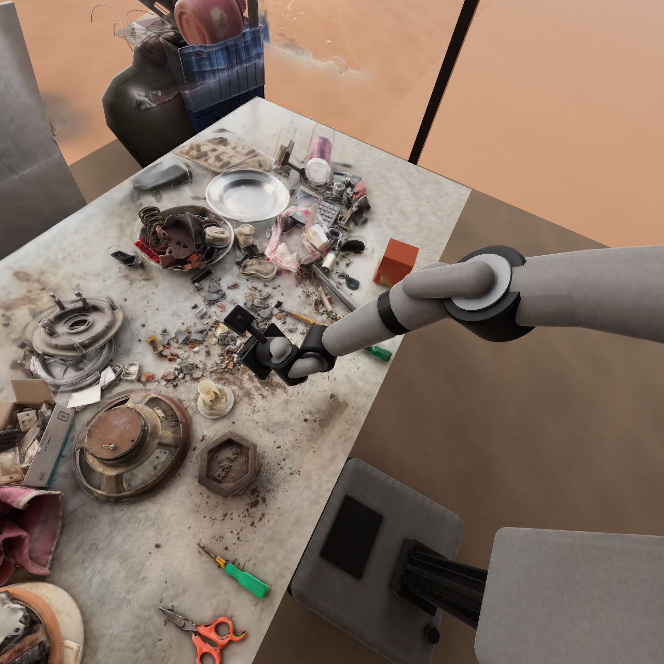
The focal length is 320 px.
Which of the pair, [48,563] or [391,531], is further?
[391,531]

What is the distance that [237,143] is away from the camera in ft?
3.627

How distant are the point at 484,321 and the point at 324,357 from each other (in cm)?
25.9

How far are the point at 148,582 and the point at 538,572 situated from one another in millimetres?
573

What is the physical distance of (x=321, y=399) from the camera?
0.710 meters

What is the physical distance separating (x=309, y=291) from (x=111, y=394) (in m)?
0.500

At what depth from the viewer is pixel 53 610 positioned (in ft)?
1.456

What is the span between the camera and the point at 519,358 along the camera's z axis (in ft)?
5.752

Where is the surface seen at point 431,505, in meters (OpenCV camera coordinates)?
(0.363, 0.631, 1.162)

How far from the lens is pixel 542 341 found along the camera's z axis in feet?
6.017

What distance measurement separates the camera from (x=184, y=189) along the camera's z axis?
3.209ft

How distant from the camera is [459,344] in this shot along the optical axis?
1747 mm

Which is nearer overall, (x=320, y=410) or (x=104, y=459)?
(x=104, y=459)

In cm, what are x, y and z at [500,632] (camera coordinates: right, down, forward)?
(19.8, 35.3, 37.5)

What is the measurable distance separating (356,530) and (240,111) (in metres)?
1.590

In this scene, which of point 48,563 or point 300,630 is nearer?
point 48,563

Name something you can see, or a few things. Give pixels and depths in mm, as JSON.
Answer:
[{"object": "dark brown hexagonal weight", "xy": [227, 466], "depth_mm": 591}, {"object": "cream plastic component", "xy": [227, 398], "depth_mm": 661}, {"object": "round metal disc", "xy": [55, 345], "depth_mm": 653}, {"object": "empty steel plate", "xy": [239, 196], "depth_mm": 989}]

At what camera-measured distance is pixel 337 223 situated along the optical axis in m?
0.993
